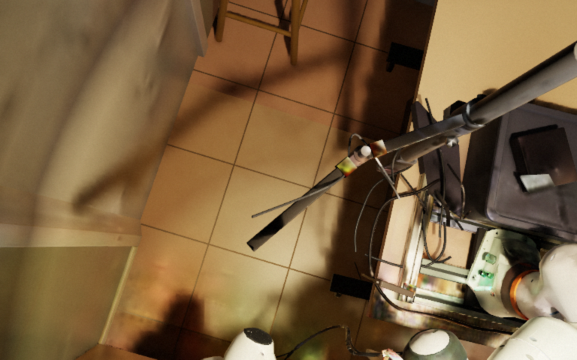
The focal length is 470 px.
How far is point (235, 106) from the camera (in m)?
2.072
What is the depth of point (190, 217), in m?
1.989
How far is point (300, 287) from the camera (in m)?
1.985
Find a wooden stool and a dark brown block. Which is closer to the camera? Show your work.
Wooden stool: pixel (294, 40), depth ≈ 191.7 cm
Dark brown block: pixel (533, 152), depth ≈ 106.4 cm
Comparison: 106.4 < 191.7
Closer: dark brown block
